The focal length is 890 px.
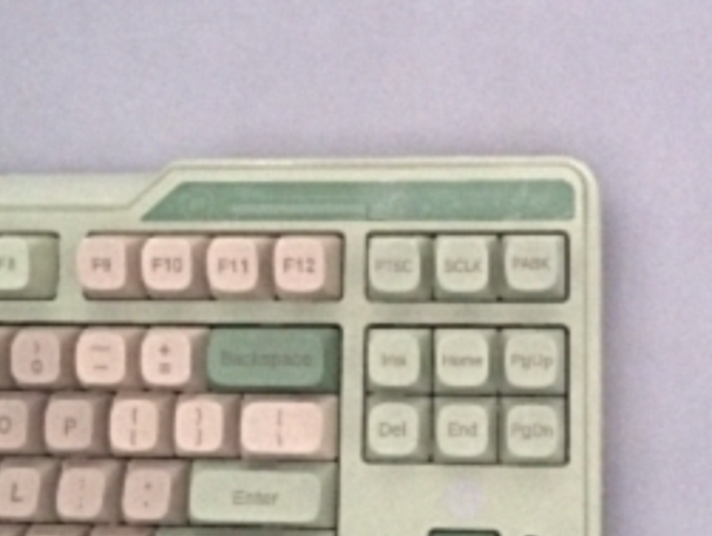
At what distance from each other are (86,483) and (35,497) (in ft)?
0.05

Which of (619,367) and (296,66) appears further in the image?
(296,66)

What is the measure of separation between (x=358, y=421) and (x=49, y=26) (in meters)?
0.18

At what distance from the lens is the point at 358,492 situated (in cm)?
25.3

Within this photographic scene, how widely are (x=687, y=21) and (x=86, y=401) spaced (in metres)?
0.22

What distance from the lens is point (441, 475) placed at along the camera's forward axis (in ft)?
0.82

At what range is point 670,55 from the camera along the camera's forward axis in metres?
0.28

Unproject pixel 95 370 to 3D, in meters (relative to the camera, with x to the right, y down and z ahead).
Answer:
(-0.073, 0.029, 0.266)

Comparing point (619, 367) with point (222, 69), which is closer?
point (619, 367)

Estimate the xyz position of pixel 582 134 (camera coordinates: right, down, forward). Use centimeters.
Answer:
(7.4, -4.3, 28.2)

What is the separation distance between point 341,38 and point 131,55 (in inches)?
2.87

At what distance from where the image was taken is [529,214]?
250 mm

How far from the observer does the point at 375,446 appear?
9.76 inches

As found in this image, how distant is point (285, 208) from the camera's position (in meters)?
0.27

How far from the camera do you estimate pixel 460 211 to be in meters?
0.25

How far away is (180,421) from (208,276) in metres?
0.04

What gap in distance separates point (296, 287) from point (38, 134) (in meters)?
0.12

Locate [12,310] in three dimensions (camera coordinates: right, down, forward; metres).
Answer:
(-0.099, 0.013, 0.280)

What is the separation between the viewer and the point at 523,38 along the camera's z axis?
291mm

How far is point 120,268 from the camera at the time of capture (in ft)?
0.87
